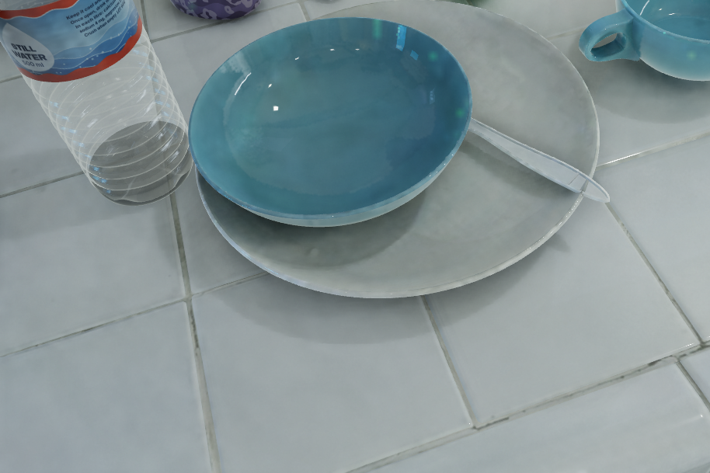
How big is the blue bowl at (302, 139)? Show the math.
True size ≈ 14.6 cm
Opposite edges: (188, 121), (469, 121)
Size in pixels = 469 − 188 = 281 px
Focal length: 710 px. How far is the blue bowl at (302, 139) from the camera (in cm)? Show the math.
Distance from the camera = focal length × true size / size in pixels = 710 × 14.6 / 281 = 36.9 cm
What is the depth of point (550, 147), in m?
0.386
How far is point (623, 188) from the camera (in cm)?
38.7
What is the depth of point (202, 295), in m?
0.364
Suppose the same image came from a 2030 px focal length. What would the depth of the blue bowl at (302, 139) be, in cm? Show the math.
Distance from the camera = focal length × true size / size in pixels = 2030 × 14.6 / 281 = 105.5 cm
